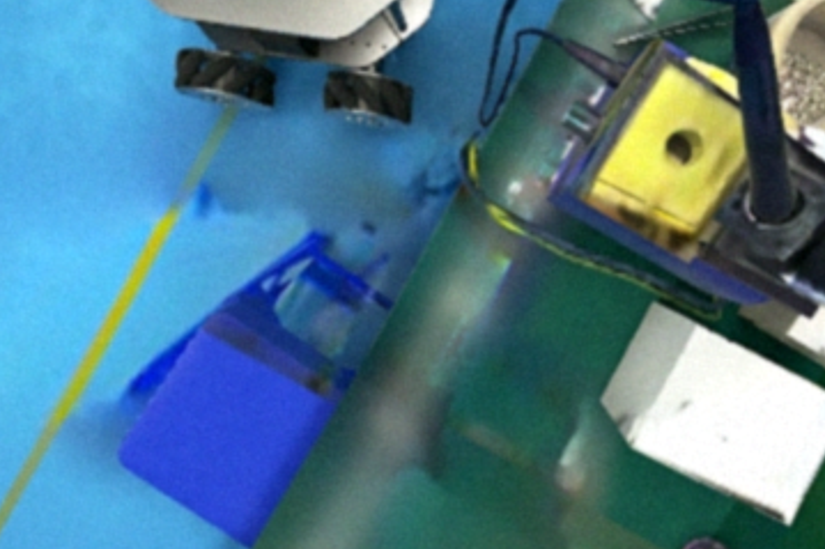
Input: How wide is the white box at (775, 428), for grasping purposes? Tell me briefly.
Output: 9.3 centimeters
Input: Which one's further back, the white box at (775, 428) or the blue plastic stool? Tell me briefly.
Output: The blue plastic stool, I'd say.
